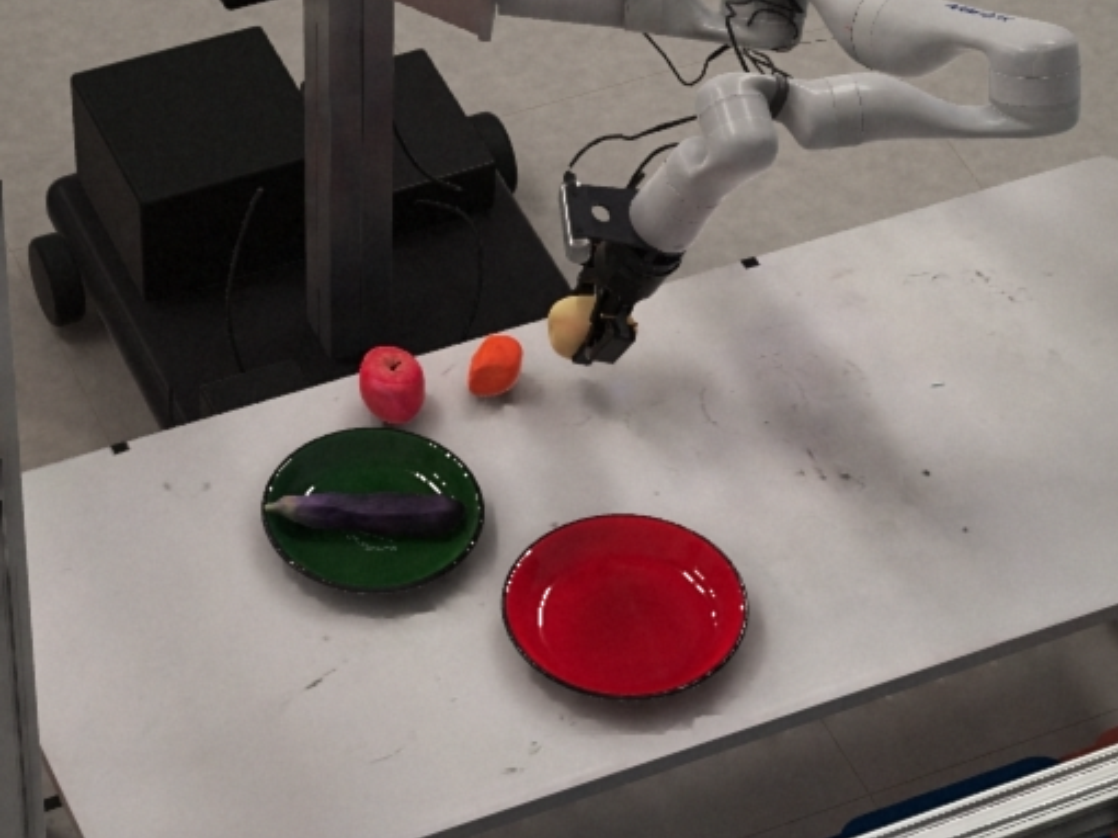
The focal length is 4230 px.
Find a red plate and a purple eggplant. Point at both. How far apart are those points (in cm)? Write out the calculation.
Red plate: pixel (639, 593), depth ~ 426.9 cm
Purple eggplant: pixel (354, 512), depth ~ 428.9 cm
Offset in the image plane ~ 30.0 cm
Depth offset = 428.9 - 426.9 = 2.0 cm
Total distance = sqrt(offset in the image plane**2 + depth offset**2) = sqrt(30.0**2 + 2.0**2) = 30.1 cm
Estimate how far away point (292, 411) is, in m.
4.42
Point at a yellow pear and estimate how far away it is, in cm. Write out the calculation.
Location: (566, 336)
Edge pixels: (562, 357), (574, 296)
Apparent size = sqrt((574 - 562)**2 + (357 - 296)**2) = 62 px
Physical size ~ 6.4 cm
Depth = focal length * physical size / apparent size = 4230 * 6.4 / 62 = 436.6 cm
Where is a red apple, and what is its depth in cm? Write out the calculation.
Location: (395, 400)
Edge pixels: (392, 346), (392, 423)
Apparent size = 423 - 346 = 77 px
Physical size ~ 8.0 cm
Depth = focal length * physical size / apparent size = 4230 * 8.0 / 77 = 439.5 cm
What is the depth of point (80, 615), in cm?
420.9
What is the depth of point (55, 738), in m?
4.10
